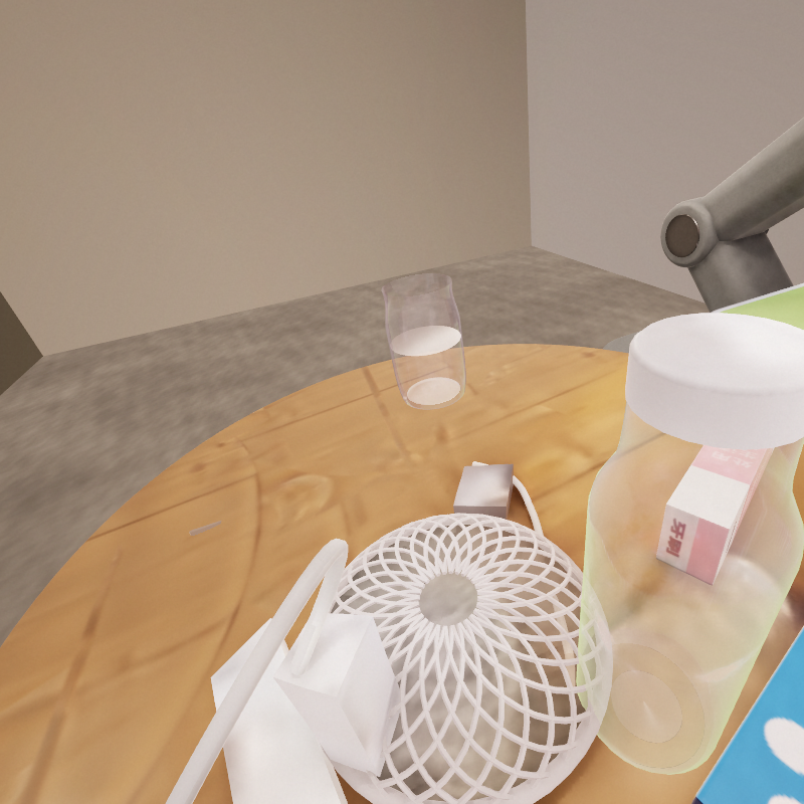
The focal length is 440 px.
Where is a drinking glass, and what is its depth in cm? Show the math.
Pixel: (423, 382)
Opposite edges: (414, 275), (436, 408)
Apparent span = √((436 - 414)² + (408 - 275)²) = 135 px
Actual span ≈ 15.2 cm
Depth = focal length · actual span / apparent span = 440 · 15.2 / 135 = 49.5 cm
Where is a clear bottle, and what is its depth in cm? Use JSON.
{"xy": [718, 544], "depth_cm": 13.0}
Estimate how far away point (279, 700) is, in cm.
23.0
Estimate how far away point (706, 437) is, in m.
0.117
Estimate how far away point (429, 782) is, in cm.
19.0
